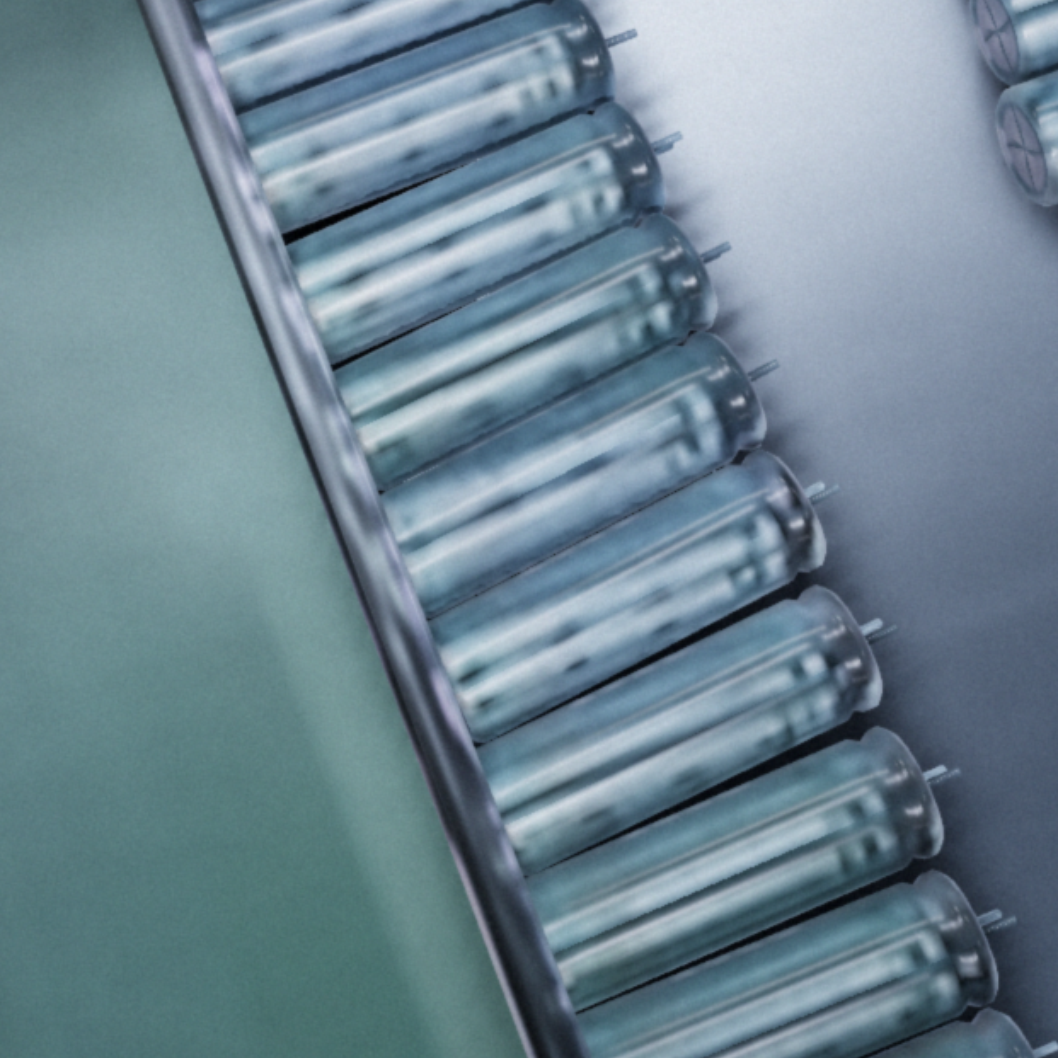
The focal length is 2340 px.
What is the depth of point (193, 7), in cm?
24.9
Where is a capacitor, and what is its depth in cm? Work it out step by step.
Position in the image: (621, 626)
Endpoints: (610, 526), (671, 643)
Span in the image = sqrt((671 - 610)**2 + (643 - 526)**2) = 132 px
Physical span ~ 1.3 cm
Depth = focal length * physical span / span in the image = 2340 * 1.3 / 132 = 23.0 cm
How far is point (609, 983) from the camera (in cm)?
22.3
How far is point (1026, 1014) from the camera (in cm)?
23.3
